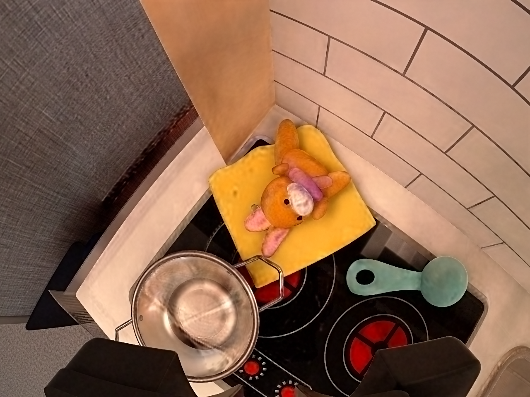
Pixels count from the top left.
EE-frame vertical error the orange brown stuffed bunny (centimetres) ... up by 9.5
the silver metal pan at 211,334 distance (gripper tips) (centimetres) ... 8.5
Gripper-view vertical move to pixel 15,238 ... up
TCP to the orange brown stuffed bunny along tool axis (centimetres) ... 8.3
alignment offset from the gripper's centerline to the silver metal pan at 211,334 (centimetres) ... left by 4.5, down by 1.5
